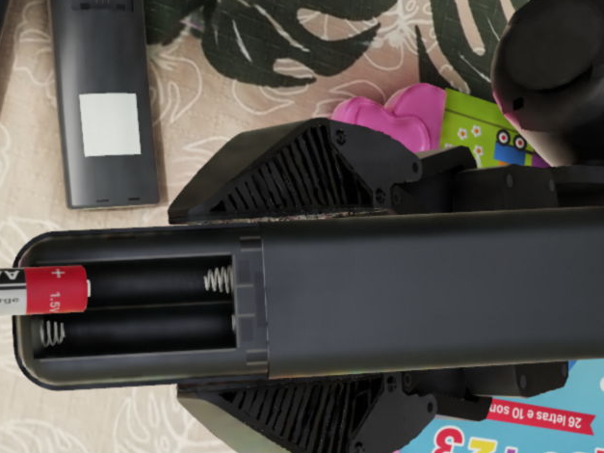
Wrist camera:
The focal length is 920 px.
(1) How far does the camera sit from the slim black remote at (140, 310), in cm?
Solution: 22.4
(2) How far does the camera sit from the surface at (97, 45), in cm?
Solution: 44.2
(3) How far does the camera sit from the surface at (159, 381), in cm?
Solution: 22.1
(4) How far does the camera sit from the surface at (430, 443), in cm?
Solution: 51.3
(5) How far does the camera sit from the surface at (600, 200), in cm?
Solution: 41.4
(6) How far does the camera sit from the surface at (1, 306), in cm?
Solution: 19.1
